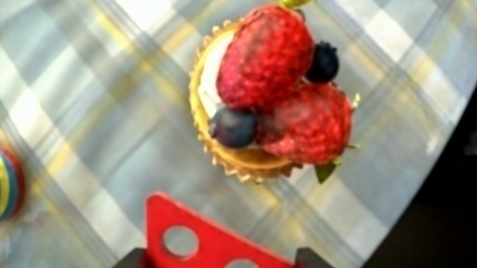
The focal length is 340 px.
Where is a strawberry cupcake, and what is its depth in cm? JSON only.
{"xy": [270, 61], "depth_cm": 9.2}
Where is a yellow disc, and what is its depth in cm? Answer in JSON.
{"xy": [4, 181], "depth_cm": 13.7}
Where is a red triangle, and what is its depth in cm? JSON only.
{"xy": [161, 215], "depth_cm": 9.7}
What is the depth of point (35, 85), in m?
0.168
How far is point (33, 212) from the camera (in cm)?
15.4
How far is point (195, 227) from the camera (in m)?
0.096
